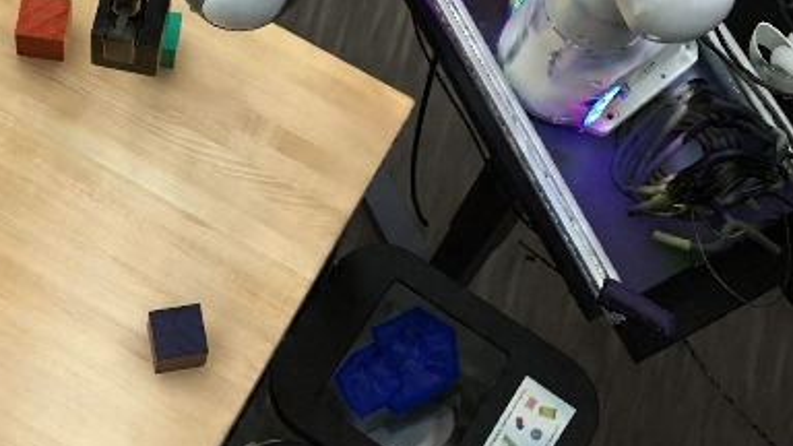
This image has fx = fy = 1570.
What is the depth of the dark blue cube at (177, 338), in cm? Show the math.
True size ≈ 6.3 cm
Edges: (172, 307), (182, 369)
Size in pixels = √((182 - 172)² + (369 - 307)²) = 63 px
Depth = focal length × true size / size in pixels = 1570 × 6.3 / 63 = 157.0 cm
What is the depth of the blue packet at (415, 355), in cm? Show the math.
True size ≈ 18.3 cm
Edges: (340, 392), (456, 335)
Size in pixels = √((456 - 340)² + (392 - 335)²) = 129 px
Depth = focal length × true size / size in pixels = 1570 × 18.3 / 129 = 222.7 cm
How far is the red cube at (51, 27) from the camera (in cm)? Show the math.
True size ≈ 5.4 cm
Edges: (17, 22), (70, 30)
Size in pixels = √((70 - 17)² + (30 - 22)²) = 54 px
Depth = focal length × true size / size in pixels = 1570 × 5.4 / 54 = 157.0 cm
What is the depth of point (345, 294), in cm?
206.0
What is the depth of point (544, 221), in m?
1.66
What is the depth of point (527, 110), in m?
1.69
